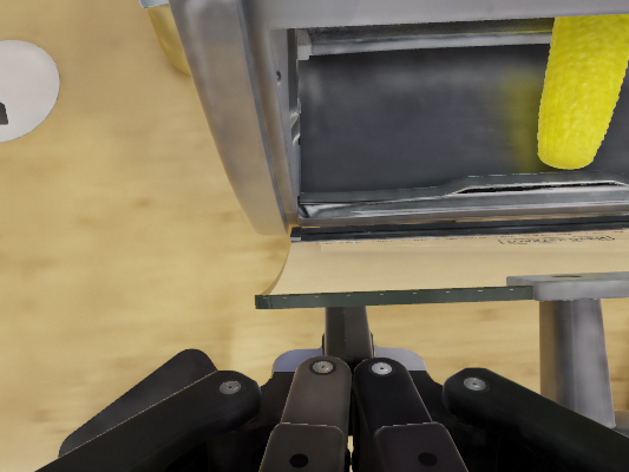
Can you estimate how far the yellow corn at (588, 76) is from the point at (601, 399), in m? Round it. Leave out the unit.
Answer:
0.20
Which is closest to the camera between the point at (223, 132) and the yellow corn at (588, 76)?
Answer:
point at (223, 132)
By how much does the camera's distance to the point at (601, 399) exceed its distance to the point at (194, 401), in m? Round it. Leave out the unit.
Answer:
0.03
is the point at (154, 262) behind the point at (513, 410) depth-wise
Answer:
Yes
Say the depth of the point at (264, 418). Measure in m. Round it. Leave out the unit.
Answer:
0.10
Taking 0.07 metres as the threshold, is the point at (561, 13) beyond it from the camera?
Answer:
Yes
